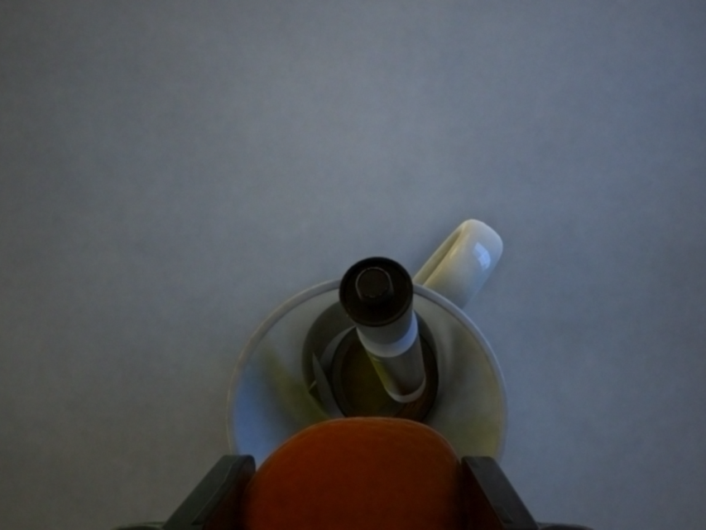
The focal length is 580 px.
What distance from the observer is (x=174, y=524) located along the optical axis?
0.087m

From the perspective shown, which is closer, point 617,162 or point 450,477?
point 450,477

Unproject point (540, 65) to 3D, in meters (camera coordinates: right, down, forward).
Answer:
(0.089, -0.094, 0.272)

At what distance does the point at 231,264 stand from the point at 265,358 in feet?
0.312

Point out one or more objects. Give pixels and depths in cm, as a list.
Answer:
- black marker [386,361]: 17.7 cm

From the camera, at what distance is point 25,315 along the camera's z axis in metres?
0.281

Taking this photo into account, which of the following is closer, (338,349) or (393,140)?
(338,349)

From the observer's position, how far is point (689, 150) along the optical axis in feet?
0.885

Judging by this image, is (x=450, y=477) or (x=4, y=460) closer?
(x=450, y=477)

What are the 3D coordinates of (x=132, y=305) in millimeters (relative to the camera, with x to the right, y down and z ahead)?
(-104, 19, 279)

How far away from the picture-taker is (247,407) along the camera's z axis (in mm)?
181

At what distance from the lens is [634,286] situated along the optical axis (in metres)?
0.271

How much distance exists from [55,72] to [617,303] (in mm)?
287

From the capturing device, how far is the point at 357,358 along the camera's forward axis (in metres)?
0.253

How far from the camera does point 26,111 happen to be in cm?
28.0

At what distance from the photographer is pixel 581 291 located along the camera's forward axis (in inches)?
10.71

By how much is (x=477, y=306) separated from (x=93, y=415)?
0.621 ft

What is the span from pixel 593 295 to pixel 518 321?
3.8 centimetres
